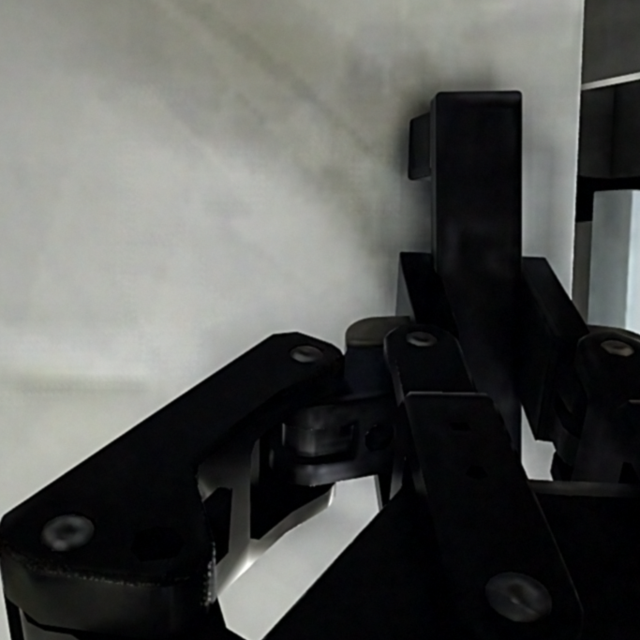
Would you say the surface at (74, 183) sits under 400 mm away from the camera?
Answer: yes
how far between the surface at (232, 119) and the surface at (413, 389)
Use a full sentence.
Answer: Taking depth into account, the surface at (232, 119) and the surface at (413, 389) are 91 mm apart.
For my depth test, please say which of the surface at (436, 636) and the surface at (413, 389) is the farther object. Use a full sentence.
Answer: Of the two, the surface at (436, 636) and the surface at (413, 389), the farther is the surface at (413, 389).
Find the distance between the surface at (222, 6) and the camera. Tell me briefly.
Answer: The scene depth at the surface at (222, 6) is 175 mm.
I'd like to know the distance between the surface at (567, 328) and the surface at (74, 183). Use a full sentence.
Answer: From the surface at (567, 328) to the surface at (74, 183) it is 110 mm.
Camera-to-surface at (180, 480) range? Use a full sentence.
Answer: The surface at (180, 480) appears at a camera distance of 94 mm.
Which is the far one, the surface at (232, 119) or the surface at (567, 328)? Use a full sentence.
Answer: Ranking the surface at (232, 119) and the surface at (567, 328) by depth, the farther comes out as the surface at (232, 119).
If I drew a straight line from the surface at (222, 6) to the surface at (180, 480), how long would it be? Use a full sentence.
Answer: Going straight from the surface at (222, 6) to the surface at (180, 480) covers 121 mm.
